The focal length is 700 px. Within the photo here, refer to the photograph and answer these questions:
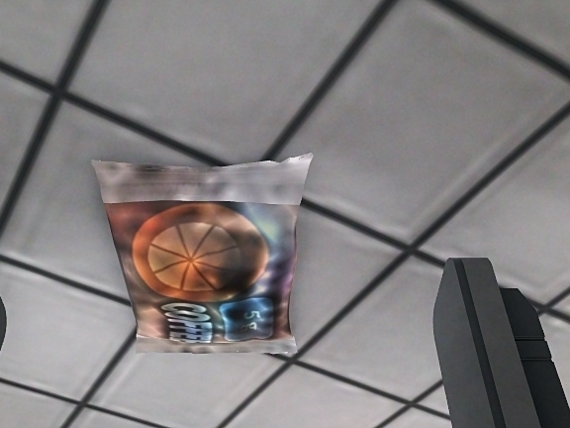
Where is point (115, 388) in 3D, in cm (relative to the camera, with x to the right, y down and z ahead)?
(-4.5, 4.7, 18.5)

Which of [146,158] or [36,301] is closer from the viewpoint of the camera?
[146,158]

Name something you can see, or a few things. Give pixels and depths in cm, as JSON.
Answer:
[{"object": "dark brown wrapped candy", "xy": [208, 240], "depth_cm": 13.5}]

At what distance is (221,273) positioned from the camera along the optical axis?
0.458 feet

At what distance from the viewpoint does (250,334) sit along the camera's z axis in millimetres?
158

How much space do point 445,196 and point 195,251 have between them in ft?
0.165

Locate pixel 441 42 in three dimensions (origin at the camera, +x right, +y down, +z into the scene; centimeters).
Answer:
(2.5, -2.8, 11.3)

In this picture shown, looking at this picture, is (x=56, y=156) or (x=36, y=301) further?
(x=36, y=301)

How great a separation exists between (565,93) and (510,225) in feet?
0.106

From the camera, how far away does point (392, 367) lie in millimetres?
177

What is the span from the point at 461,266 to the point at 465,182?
0.062ft

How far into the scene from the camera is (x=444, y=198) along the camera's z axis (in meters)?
0.137

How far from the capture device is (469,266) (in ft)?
0.405

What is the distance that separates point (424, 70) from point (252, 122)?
3.1 centimetres

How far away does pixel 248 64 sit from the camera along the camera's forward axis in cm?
11.6

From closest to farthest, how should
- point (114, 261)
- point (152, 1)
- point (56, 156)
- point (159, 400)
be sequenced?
1. point (152, 1)
2. point (56, 156)
3. point (114, 261)
4. point (159, 400)

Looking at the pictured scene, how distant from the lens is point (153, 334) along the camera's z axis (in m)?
0.159

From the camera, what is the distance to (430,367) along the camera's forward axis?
6.97 inches
